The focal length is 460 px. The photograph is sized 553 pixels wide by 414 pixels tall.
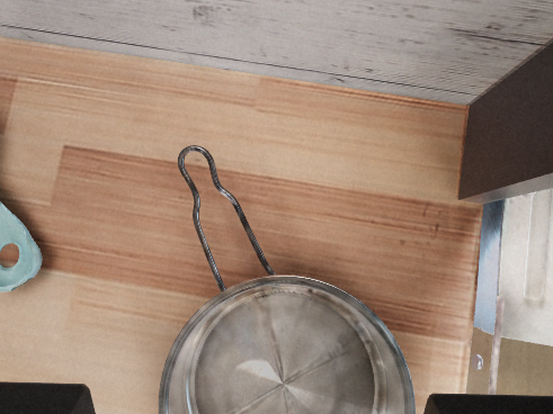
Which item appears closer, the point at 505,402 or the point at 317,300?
the point at 505,402

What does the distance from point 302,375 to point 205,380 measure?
4.3 centimetres

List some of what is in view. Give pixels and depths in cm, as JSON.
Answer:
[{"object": "silver metal pan", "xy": [291, 393], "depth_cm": 20.6}]

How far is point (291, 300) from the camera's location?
0.210m

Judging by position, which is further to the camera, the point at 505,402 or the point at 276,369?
the point at 276,369

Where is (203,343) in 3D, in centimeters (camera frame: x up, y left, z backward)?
(-6.1, 3.3, -20.8)

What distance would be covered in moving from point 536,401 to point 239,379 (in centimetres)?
17.4

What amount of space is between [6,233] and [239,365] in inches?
4.90

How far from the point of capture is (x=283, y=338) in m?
0.209

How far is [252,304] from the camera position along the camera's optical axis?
0.210 meters

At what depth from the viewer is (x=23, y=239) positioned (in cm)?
21.0

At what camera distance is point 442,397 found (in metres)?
0.048

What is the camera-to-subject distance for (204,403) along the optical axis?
0.205 meters

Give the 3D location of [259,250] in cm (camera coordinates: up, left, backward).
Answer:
(-1.8, 0.7, -18.6)

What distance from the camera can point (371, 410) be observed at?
0.206 metres

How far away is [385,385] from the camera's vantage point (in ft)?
0.668

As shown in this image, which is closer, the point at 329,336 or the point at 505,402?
the point at 505,402

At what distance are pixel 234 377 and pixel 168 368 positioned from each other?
0.038 meters
